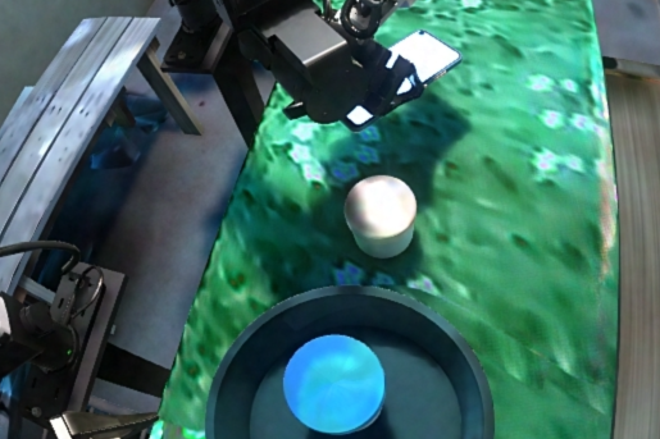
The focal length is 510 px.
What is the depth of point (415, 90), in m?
0.543
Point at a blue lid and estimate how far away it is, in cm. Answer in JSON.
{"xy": [347, 392], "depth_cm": 39.0}
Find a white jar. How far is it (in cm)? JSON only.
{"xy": [368, 202], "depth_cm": 53.0}
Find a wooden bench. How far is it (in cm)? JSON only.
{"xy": [62, 118], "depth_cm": 103.7}
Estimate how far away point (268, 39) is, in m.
0.374
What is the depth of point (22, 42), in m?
1.219
